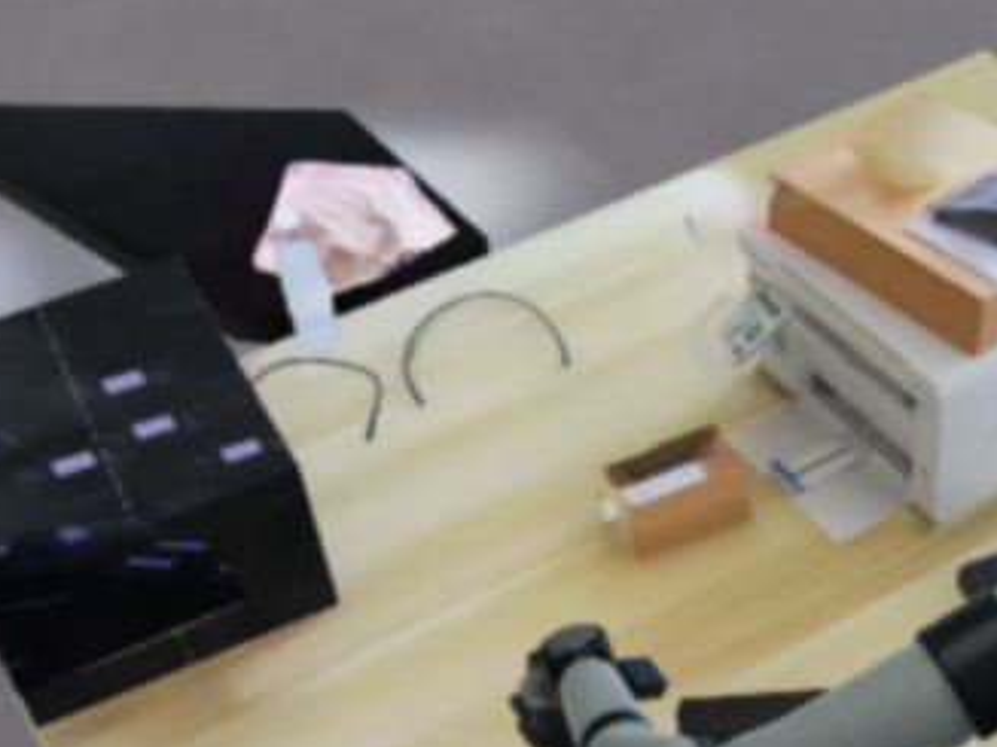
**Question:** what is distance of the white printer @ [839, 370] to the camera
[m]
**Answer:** 2.01 metres

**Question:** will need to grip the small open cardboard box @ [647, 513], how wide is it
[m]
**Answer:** 0.12 metres

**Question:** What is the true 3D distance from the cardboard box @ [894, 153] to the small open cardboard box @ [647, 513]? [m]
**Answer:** 0.53 metres

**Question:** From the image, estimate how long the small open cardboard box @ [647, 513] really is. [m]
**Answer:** 0.19 metres

